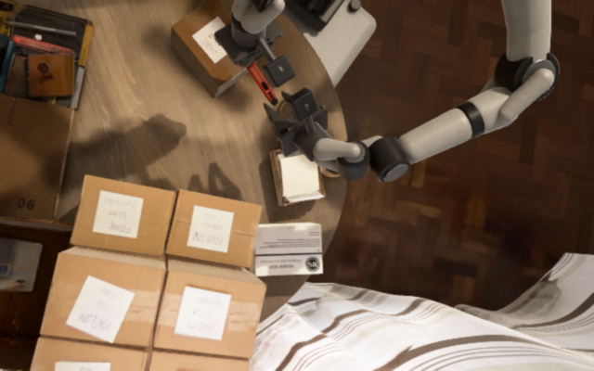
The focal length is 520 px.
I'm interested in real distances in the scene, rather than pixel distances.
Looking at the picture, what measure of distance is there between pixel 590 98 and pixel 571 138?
0.214 metres

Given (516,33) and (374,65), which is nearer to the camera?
(516,33)

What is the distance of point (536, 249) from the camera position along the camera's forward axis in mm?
2251

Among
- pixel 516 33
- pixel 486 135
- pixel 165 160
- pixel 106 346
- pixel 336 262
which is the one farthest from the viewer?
pixel 486 135

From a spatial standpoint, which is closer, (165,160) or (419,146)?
(419,146)

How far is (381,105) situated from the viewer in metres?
2.095

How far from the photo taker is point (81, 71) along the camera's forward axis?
3.576 ft

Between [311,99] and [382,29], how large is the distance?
1374mm

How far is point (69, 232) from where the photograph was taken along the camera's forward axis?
1020mm

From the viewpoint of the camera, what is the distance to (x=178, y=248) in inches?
34.82

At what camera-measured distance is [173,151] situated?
1139 millimetres

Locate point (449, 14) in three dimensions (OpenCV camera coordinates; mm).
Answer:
(638, -715, 2188)

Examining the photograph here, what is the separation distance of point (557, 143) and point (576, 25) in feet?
1.794

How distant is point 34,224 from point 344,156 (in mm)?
566

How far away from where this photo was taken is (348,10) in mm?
1856

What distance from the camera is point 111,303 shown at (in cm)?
73.3

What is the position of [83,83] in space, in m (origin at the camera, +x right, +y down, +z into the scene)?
(-0.447, -0.215, 1.098)
